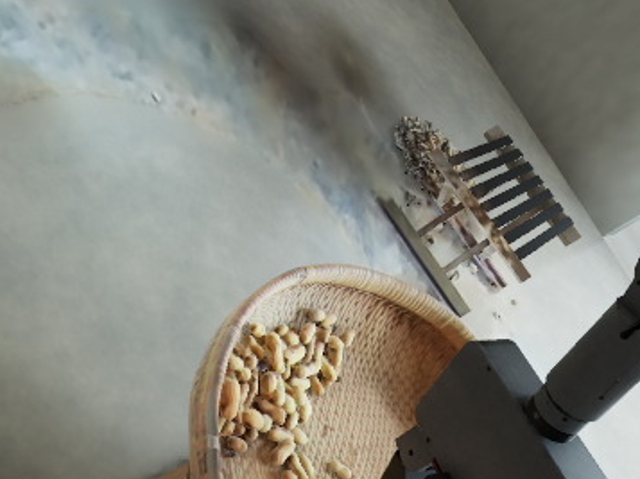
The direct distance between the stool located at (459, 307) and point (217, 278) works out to 0.64 m.
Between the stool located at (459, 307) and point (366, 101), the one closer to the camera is the stool located at (459, 307).
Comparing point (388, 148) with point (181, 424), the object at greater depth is point (388, 148).
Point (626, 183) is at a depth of 2.50 m.
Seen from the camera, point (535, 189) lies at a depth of 1.90 m.
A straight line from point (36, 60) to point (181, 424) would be 0.73 m long.
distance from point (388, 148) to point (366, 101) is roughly 0.15 m
